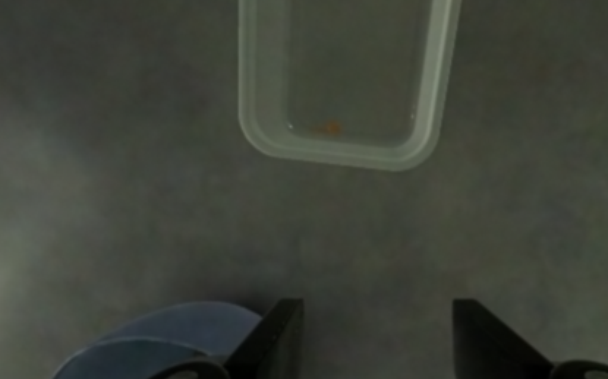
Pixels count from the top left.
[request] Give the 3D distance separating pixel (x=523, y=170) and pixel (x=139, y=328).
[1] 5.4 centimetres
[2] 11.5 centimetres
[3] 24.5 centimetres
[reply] [3]
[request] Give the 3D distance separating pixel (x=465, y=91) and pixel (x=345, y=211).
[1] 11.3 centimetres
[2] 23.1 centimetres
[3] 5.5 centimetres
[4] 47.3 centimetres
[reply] [1]
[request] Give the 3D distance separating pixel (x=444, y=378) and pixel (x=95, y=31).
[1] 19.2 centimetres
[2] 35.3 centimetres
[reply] [2]
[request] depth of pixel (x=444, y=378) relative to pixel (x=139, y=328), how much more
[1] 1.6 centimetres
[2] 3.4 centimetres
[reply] [2]
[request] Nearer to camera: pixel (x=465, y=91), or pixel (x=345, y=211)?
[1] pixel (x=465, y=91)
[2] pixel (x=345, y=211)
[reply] [1]
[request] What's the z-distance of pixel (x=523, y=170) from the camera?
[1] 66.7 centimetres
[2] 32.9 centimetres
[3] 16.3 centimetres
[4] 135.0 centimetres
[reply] [3]
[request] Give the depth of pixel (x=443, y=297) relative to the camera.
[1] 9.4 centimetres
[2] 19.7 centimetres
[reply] [2]
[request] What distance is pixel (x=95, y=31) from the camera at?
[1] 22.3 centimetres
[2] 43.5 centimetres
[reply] [1]
